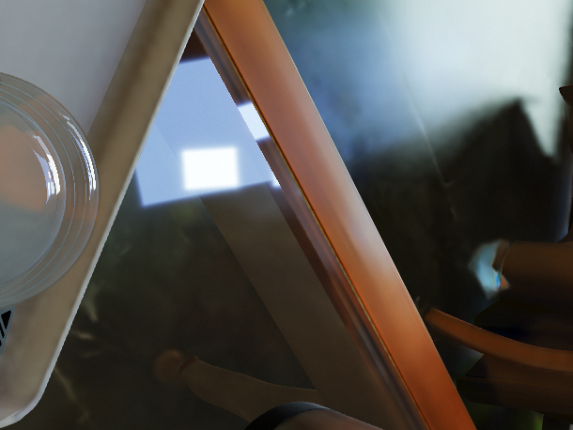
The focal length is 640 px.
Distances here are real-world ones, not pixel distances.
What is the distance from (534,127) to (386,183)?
42.8 cm

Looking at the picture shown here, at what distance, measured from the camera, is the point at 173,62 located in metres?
0.288

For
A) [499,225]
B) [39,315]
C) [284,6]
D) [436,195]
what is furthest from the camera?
[499,225]

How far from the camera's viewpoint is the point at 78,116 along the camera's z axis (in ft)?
0.920

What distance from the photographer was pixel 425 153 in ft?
3.353

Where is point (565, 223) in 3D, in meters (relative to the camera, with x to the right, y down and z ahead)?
(0.556, 0.017, 1.300)

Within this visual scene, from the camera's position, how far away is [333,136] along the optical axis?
0.897 metres

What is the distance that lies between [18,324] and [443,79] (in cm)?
90.8

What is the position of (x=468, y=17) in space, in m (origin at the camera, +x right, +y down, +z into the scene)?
(0.307, -0.334, 1.091)

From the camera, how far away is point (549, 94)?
4.122ft

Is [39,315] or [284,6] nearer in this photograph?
[39,315]

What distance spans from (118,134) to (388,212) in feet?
2.372

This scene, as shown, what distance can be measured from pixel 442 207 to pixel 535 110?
1.098 ft

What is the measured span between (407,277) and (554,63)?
585 mm

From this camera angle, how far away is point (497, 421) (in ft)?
3.787

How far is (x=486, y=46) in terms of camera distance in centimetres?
112.4

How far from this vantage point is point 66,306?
10.28 inches

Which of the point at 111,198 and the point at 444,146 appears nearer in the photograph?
the point at 111,198

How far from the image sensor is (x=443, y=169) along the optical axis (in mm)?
1052

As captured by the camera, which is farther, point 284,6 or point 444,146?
point 444,146

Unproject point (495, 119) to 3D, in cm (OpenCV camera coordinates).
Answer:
(36.8, -16.8, 114.4)

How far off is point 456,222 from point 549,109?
362 millimetres

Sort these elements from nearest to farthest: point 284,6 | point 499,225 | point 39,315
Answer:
point 39,315
point 284,6
point 499,225
